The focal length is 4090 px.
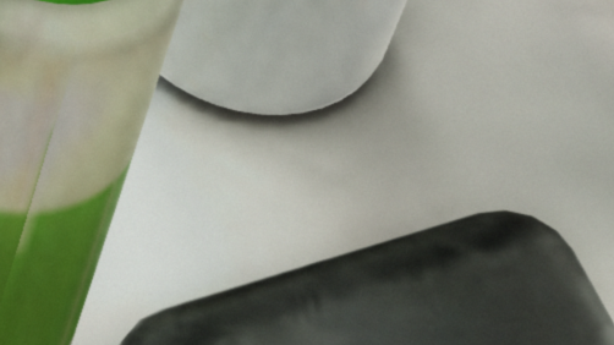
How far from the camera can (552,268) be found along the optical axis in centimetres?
50.2

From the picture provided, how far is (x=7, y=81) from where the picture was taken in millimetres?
404

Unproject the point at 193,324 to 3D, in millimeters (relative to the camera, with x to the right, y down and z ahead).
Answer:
(-14, 18, 489)

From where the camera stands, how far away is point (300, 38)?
520 mm

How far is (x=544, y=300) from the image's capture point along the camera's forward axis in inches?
19.65

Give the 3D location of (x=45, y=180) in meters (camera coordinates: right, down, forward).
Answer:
(-0.027, 0.001, 0.417)

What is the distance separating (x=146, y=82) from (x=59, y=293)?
3.3cm

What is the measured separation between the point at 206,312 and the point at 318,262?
17 mm

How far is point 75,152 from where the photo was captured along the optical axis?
414 mm

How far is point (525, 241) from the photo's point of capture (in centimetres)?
50.4

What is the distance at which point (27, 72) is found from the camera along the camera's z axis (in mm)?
402

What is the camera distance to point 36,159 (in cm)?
41.3

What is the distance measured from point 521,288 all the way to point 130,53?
10.8 centimetres

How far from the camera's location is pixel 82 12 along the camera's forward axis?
400 millimetres

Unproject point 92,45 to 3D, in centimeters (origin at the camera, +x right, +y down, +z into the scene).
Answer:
(-2.1, -1.2, 40.1)
